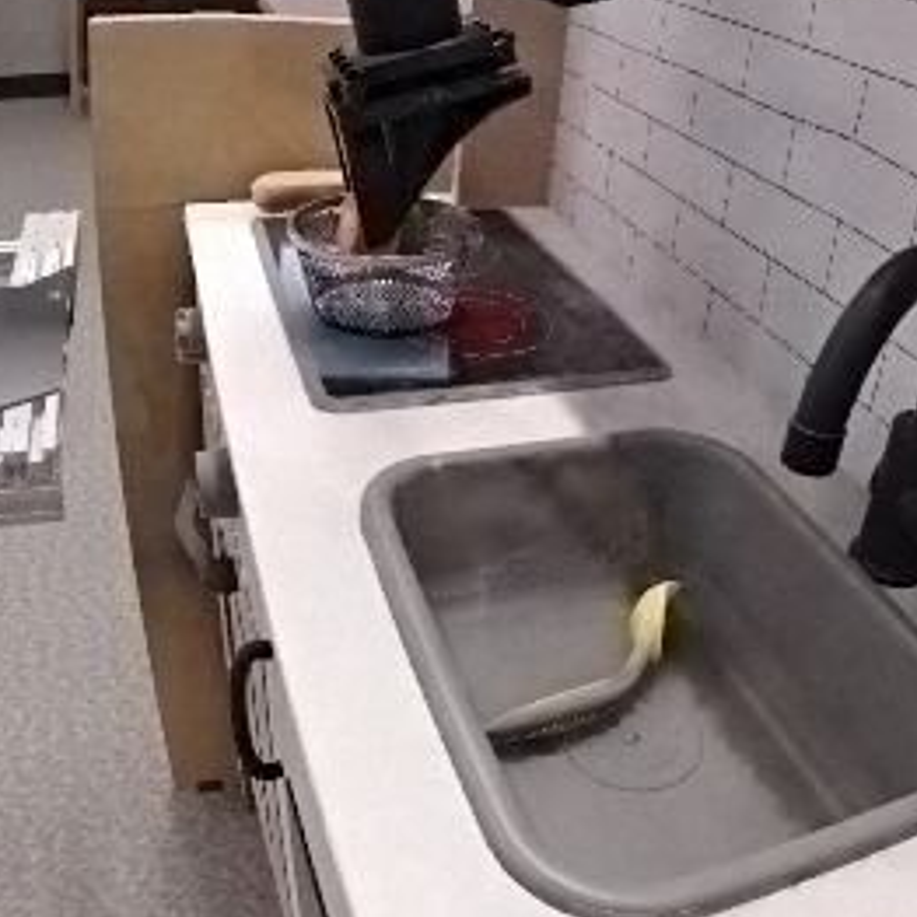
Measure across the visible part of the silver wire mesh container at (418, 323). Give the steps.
True size ≈ 8.9 cm
Opposite edges: (301, 263), (468, 270)
Apparent size = sqrt((468 - 301)^2 + (270 - 263)^2) = 167 px
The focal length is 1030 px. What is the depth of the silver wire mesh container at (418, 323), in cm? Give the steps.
Depth = focal length * true size / apparent size = 1030 * 8.9 / 167 = 54.9 cm
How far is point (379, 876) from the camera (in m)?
0.26
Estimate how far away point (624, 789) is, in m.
0.37
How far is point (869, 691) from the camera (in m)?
0.37
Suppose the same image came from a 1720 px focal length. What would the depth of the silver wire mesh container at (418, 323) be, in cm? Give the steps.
Depth = focal length * true size / apparent size = 1720 * 8.9 / 167 = 91.7 cm
